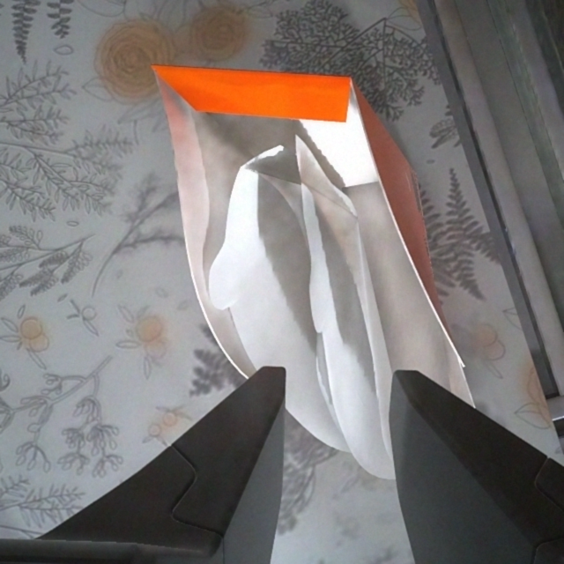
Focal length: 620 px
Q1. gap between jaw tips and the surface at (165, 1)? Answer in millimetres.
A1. 254 millimetres

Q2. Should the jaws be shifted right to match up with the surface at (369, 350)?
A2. yes

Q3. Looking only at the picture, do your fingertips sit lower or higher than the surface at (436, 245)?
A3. lower

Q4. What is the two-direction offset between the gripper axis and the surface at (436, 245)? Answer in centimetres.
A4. right: 5.7 centimetres; down: 2.7 centimetres

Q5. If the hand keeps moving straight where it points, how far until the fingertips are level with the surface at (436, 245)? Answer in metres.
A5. 0.181 metres

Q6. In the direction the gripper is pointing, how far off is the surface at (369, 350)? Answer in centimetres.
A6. 14.0 centimetres

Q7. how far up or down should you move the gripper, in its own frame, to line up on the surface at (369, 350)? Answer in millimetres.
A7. down: 61 millimetres

